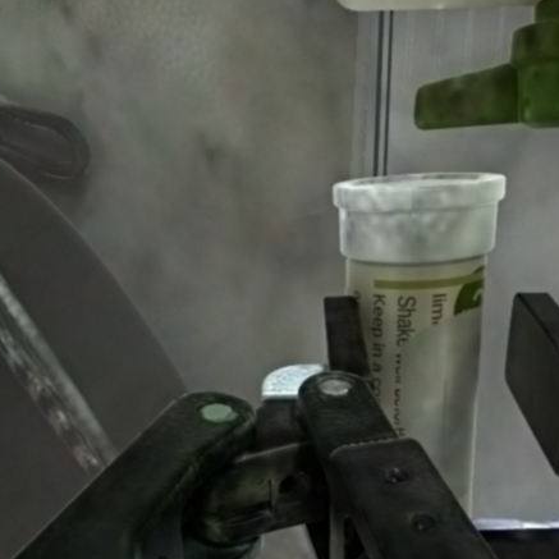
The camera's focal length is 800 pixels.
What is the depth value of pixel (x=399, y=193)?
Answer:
148 millimetres
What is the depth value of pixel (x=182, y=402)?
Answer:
121 millimetres
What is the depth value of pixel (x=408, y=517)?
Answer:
88 millimetres
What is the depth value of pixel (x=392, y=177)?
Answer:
177 millimetres
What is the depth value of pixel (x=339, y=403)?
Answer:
119 millimetres
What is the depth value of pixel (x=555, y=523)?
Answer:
97 millimetres
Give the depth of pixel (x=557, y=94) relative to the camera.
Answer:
146 millimetres
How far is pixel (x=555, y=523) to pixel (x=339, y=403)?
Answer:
35 millimetres
